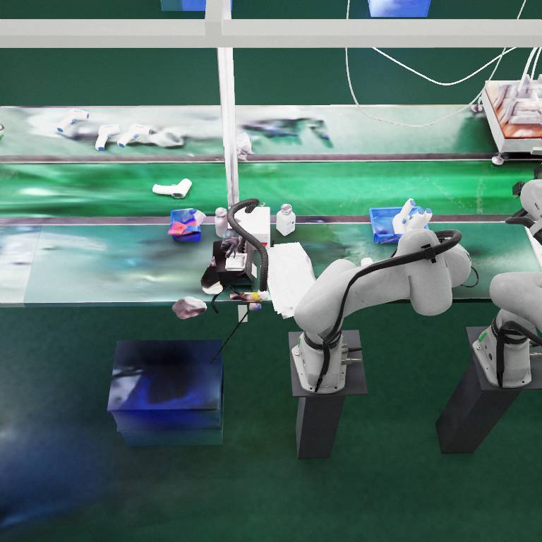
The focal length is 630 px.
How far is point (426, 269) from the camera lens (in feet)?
5.13

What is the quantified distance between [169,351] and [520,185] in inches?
55.82

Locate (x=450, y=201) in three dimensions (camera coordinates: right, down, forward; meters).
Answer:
(0.727, -0.281, 2.557)

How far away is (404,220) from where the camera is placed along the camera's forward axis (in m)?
2.36

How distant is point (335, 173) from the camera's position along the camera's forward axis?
8.668 ft

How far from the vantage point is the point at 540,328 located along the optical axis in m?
1.71

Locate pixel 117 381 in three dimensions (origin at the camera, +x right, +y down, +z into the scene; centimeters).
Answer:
(-58.7, 42.3, 241.8)

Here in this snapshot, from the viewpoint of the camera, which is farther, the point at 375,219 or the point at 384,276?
the point at 375,219

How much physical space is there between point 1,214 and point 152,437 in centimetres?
107.9

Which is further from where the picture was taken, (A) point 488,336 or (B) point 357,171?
(B) point 357,171

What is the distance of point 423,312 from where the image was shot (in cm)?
158.6

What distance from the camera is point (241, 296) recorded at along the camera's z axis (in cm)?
215.0

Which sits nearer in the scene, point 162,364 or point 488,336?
point 488,336

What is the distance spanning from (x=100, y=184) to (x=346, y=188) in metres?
1.01

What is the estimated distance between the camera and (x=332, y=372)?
6.529 ft

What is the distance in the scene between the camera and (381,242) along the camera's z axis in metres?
2.38

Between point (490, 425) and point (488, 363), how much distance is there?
0.46 m
